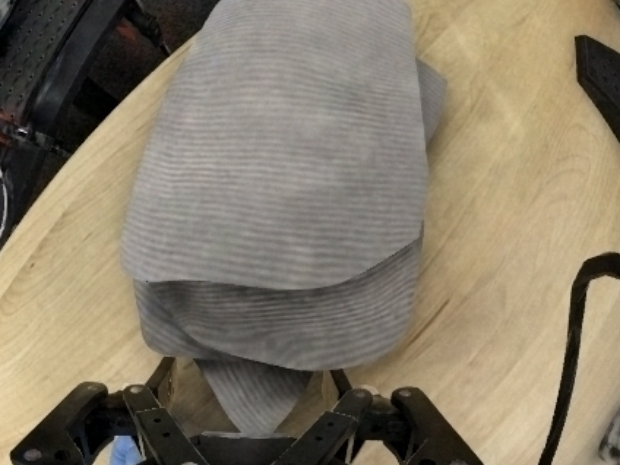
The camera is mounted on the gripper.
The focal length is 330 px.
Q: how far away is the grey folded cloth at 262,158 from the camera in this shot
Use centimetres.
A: roughly 13.5 centimetres
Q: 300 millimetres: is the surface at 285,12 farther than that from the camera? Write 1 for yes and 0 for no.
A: 0
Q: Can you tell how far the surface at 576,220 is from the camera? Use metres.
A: roughly 0.206 metres
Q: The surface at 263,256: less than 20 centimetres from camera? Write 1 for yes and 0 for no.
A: 1
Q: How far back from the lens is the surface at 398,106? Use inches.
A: roughly 5.4 inches
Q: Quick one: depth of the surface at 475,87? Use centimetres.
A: roughly 18.9 centimetres
